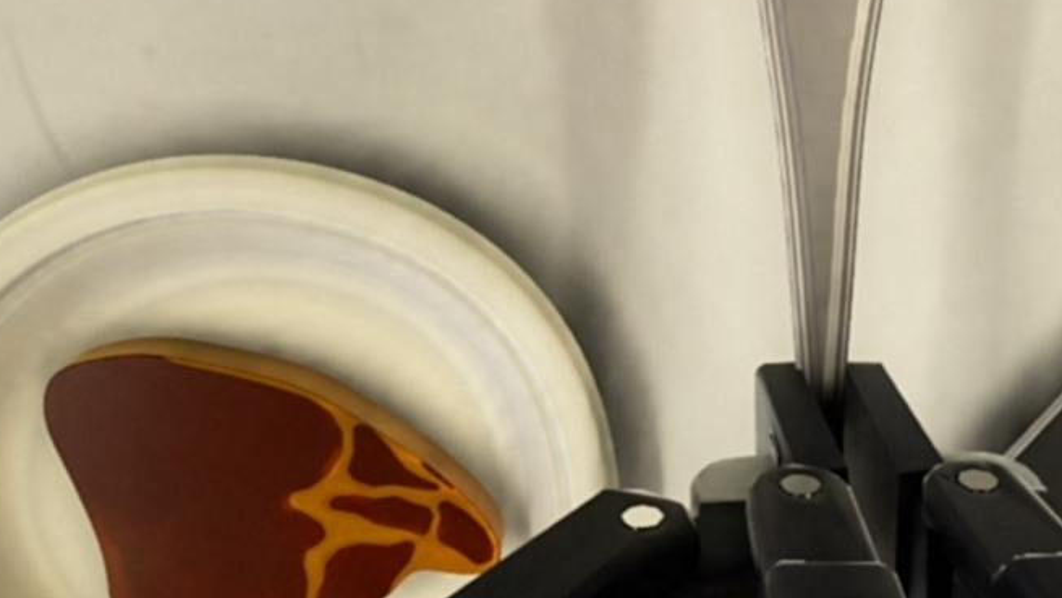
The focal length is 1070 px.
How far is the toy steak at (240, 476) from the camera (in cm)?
21.2
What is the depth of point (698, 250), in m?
0.228
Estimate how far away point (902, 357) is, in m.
0.237
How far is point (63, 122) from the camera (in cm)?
21.3
